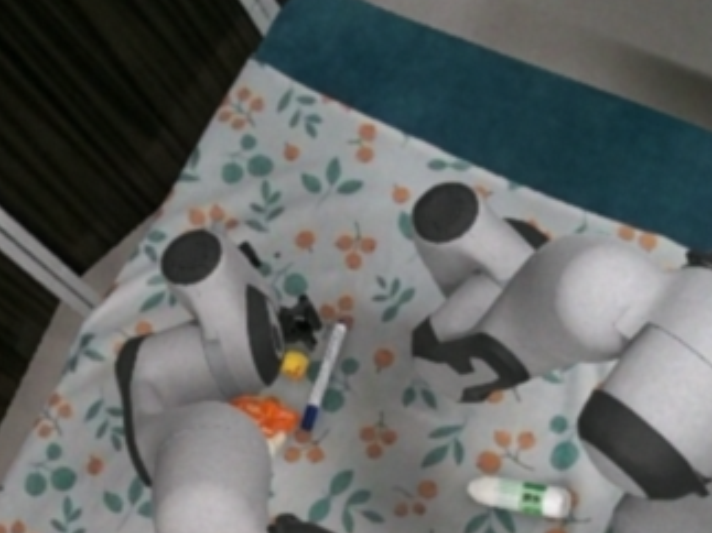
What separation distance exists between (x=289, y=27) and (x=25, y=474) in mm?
701

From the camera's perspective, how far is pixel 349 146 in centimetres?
220.5

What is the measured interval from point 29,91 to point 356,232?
547 mm

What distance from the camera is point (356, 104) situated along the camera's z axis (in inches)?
87.72

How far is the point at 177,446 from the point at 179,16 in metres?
1.099

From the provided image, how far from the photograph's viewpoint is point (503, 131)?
2159 millimetres

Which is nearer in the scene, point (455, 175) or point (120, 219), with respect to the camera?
point (455, 175)

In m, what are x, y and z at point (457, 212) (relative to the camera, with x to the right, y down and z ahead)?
(0.099, -0.053, 1.635)

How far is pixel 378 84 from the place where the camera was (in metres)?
2.230

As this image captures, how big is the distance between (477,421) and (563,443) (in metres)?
0.109

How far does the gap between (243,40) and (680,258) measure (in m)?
0.880

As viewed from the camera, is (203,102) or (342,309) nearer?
(342,309)

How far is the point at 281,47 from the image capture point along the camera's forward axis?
2290 millimetres

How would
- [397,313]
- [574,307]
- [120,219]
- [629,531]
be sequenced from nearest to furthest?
[574,307] < [629,531] < [397,313] < [120,219]

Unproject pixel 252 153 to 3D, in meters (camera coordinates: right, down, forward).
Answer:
(-0.138, -0.151, 2.239)

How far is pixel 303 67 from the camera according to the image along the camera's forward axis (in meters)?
2.269

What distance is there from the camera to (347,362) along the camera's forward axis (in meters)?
2.097

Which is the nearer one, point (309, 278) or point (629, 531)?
point (629, 531)

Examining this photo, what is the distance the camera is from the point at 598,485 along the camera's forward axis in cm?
196.0

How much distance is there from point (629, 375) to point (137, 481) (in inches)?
38.98

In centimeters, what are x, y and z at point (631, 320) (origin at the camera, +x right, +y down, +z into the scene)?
(21.5, 4.2, 130.4)

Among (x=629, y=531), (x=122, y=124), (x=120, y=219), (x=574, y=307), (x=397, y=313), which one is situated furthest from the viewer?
(x=120, y=219)

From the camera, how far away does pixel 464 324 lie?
1626 mm
